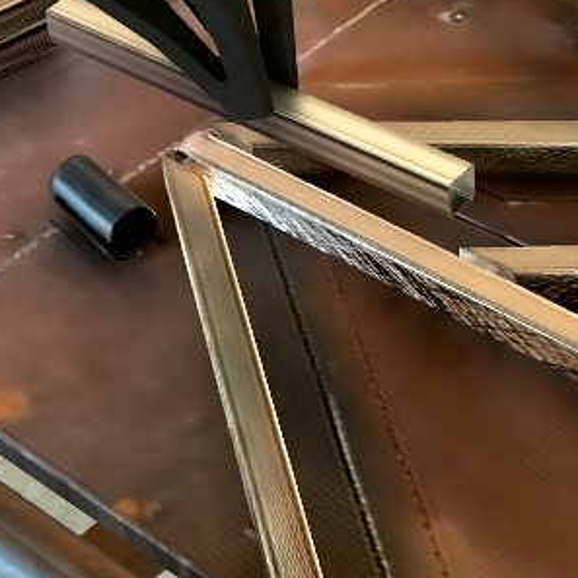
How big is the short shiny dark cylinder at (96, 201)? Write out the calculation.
Actual size ≈ 3.7 cm
Opposite edges: (59, 165), (145, 247)
Size in the image = √((145 - 59)² + (247 - 165)²) = 119 px
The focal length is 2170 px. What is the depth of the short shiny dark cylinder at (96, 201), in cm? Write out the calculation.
Depth = focal length · actual size / size in the image = 2170 · 3.7 / 119 = 67.5 cm
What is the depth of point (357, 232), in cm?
62.2
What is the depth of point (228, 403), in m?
0.571
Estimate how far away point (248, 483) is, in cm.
54.8
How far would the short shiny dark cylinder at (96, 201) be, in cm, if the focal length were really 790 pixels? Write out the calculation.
Depth = focal length · actual size / size in the image = 790 · 3.7 / 119 = 24.6 cm
